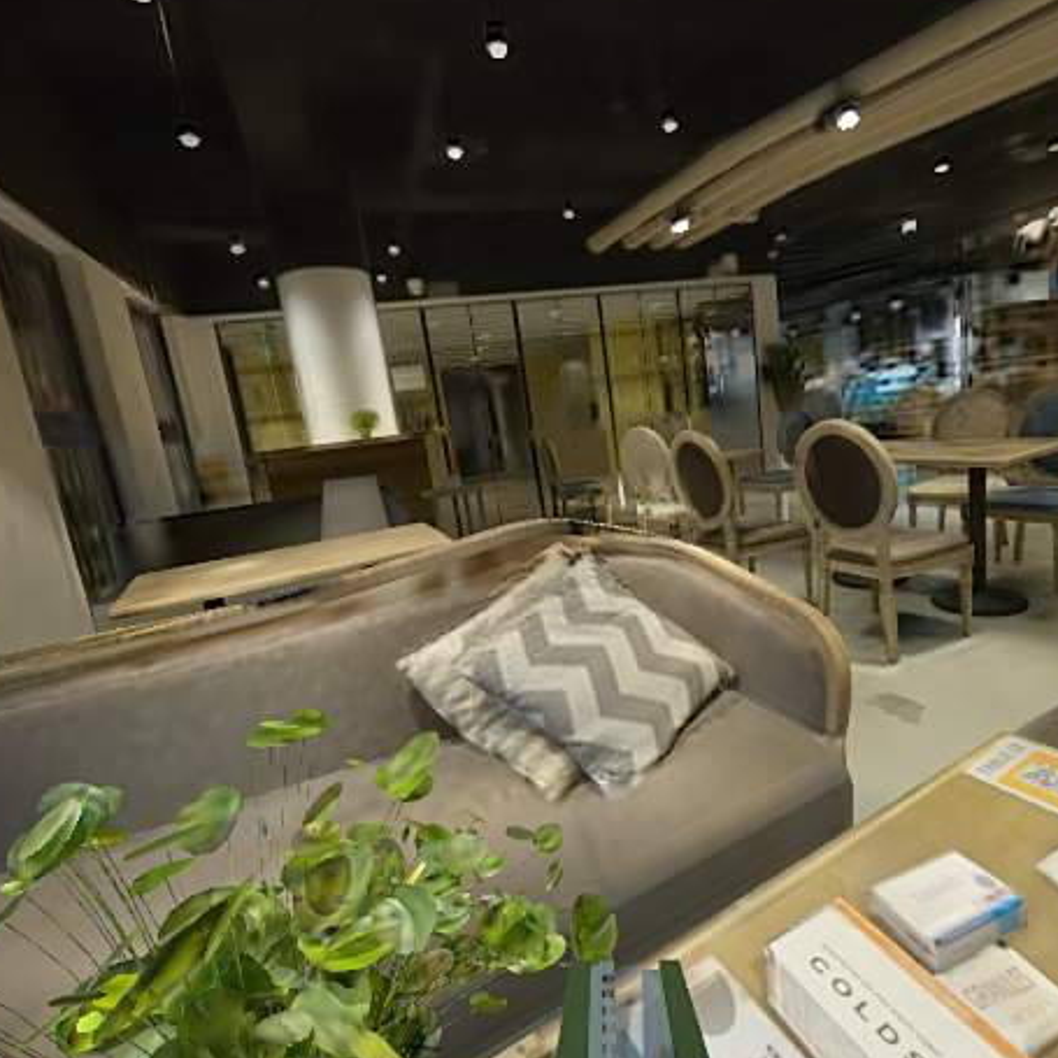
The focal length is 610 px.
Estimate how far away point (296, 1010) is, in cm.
26.7
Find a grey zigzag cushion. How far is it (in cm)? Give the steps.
Location: (608, 677)
Opposite edges: (514, 602), (677, 739)
Apparent size = sqrt((677 - 514)^2 + (739 - 602)^2) = 213 px
Actual size ≈ 43.7 cm
Distance from the camera = focal length * actual size / apparent size = 610 * 43.7 / 213 = 125.2 cm
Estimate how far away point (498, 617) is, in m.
1.300
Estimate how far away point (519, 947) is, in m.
0.315
